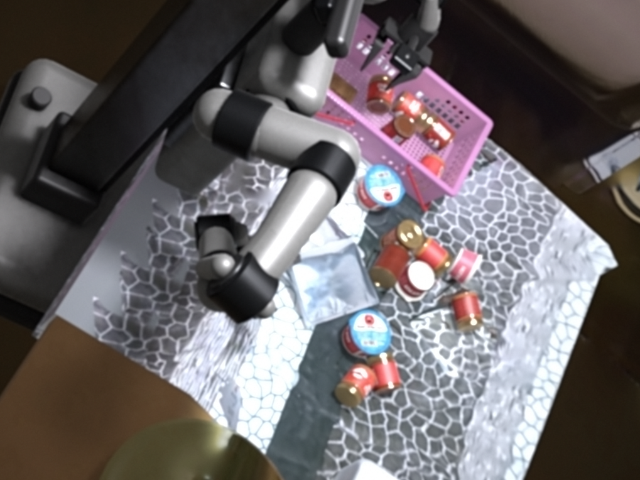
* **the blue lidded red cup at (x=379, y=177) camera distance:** 2.77 metres
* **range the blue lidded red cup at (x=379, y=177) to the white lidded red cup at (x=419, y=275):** 0.19 metres
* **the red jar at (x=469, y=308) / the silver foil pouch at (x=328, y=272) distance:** 0.29 metres
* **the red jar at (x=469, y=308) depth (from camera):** 2.77 metres
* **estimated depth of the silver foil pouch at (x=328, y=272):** 2.66 metres
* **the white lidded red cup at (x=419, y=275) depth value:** 2.75 metres
